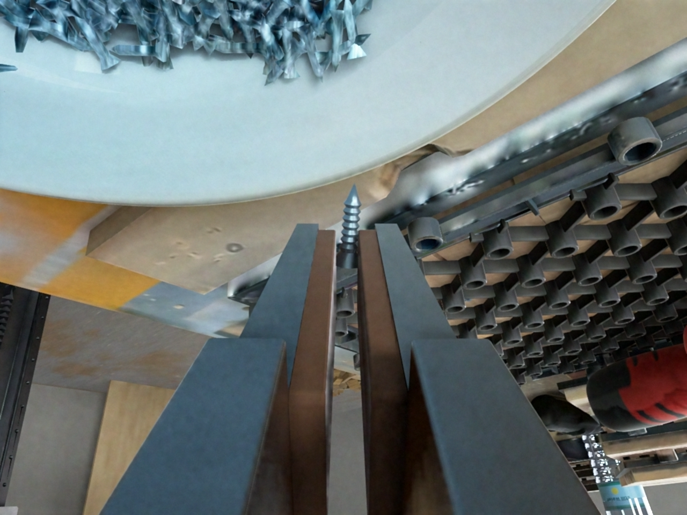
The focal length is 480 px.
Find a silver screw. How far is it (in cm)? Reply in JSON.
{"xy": [350, 257], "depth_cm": 8.0}
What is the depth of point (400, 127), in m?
0.130
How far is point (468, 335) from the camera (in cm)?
29.9
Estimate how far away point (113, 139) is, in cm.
12.9
